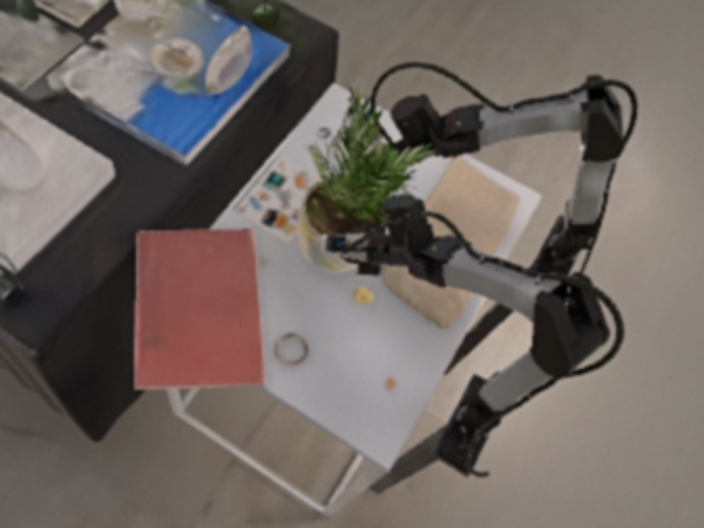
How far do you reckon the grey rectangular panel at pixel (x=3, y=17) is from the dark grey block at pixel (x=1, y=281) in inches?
about 33.2 inches
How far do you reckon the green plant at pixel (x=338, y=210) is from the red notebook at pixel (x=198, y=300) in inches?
about 13.9 inches
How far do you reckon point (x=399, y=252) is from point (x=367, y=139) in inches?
about 9.4 inches
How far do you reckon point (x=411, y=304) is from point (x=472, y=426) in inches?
about 11.9 inches
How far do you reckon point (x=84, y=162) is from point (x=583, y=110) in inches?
about 40.5 inches
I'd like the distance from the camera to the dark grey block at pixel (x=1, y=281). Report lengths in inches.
about 42.8 inches
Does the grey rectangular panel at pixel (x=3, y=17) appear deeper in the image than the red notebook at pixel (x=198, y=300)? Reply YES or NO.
YES
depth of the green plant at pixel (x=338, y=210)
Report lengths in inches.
about 47.8 inches
